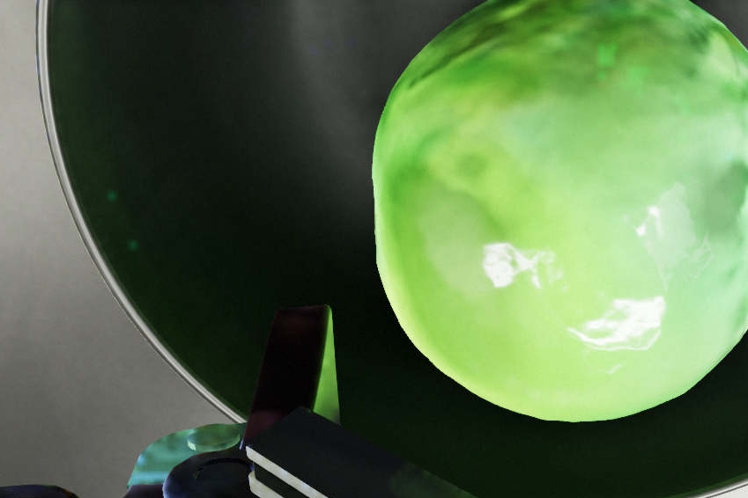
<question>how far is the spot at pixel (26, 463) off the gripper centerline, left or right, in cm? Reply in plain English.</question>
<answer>For the fingers to line up with the spot at pixel (26, 463), the hand should shift 13.4 cm left.</answer>
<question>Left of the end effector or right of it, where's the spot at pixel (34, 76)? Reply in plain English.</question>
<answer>In this image, the spot at pixel (34, 76) sits on the gripper's left.</answer>
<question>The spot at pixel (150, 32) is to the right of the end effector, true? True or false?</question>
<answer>false</answer>
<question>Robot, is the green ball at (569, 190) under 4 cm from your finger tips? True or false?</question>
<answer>true</answer>
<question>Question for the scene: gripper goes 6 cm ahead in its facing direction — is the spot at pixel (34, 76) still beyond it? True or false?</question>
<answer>true</answer>
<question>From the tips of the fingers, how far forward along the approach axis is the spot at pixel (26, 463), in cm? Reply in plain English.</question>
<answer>The gripper's remaining advance to be level with the spot at pixel (26, 463) is 11.4 cm.</answer>
